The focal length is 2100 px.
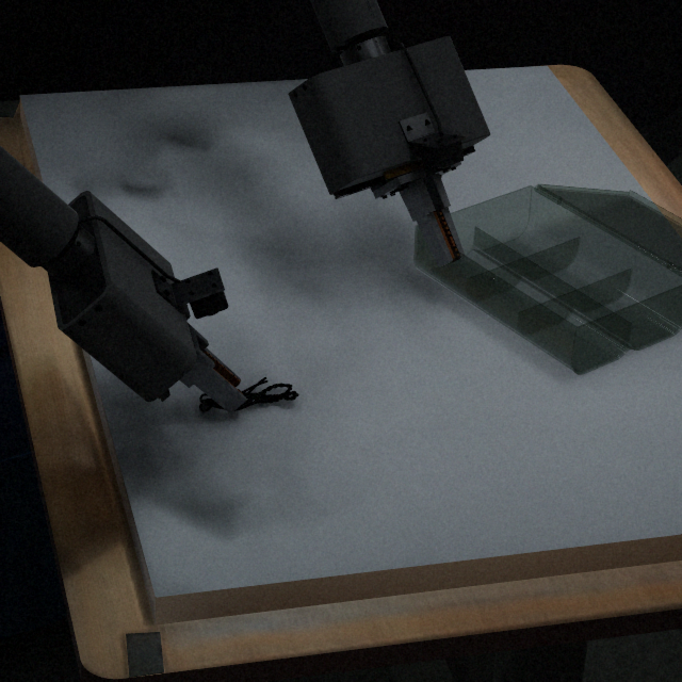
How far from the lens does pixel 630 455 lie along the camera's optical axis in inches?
56.80

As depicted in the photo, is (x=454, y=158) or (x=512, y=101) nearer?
(x=454, y=158)

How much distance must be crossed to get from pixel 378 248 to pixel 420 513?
0.349m

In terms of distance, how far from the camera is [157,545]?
1335 mm

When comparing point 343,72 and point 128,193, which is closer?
point 343,72

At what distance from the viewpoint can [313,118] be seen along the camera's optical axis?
1555mm

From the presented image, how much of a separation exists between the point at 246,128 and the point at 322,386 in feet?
1.352

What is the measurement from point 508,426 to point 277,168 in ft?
1.351

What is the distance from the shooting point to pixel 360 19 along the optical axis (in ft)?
5.166

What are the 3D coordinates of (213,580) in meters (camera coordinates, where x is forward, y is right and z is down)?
(1.307, -0.079, 0.149)

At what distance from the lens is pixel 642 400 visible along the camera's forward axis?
1.502 meters

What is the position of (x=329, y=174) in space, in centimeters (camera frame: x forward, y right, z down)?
(156.1, -0.8, -12.4)

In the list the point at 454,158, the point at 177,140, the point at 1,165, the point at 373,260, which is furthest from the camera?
the point at 177,140

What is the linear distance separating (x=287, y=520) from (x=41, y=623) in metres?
0.808

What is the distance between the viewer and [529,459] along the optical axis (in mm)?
1433

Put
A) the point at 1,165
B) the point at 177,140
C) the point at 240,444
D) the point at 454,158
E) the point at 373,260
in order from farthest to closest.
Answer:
the point at 177,140 → the point at 373,260 → the point at 454,158 → the point at 240,444 → the point at 1,165

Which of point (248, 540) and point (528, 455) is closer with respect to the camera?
point (248, 540)

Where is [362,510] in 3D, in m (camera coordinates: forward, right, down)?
(1.375, 0.014, 0.111)

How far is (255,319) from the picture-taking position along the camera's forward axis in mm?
1572

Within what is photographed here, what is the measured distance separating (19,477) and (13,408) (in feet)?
0.281

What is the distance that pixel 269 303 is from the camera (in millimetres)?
1592

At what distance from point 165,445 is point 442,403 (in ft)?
0.663

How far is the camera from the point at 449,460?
1428 millimetres
